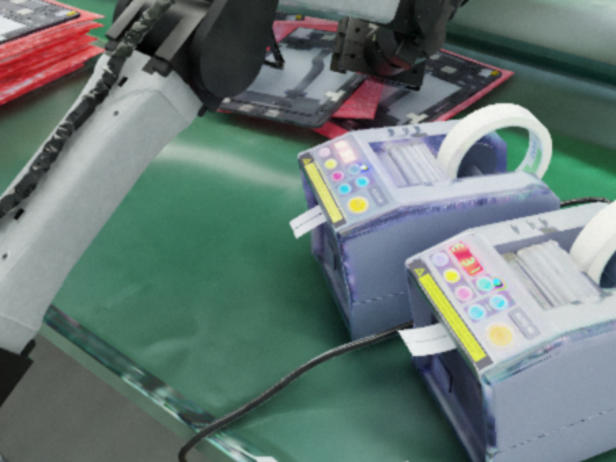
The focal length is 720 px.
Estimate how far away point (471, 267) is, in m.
0.476
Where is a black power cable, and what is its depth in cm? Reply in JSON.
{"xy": [210, 431], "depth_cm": 51.9}
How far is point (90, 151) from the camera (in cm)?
44.6
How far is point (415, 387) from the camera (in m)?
0.557
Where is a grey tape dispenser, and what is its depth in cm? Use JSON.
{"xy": [554, 398], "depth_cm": 44.3}
